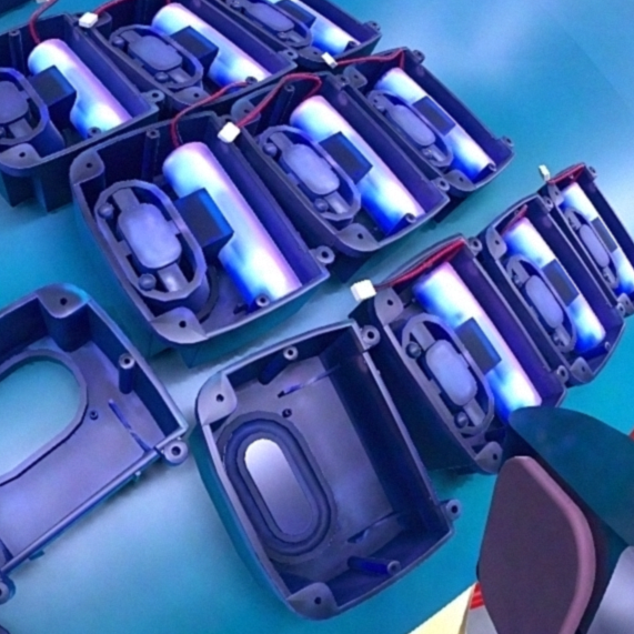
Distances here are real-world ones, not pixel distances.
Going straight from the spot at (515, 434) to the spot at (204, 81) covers 0.20m.
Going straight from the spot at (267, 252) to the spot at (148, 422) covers 0.07m.
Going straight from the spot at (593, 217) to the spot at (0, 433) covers 0.29m.
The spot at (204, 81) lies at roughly 0.21m from the camera.
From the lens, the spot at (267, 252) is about 0.17m away.
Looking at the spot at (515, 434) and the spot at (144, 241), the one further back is the spot at (144, 241).
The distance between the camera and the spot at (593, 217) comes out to 0.25m.
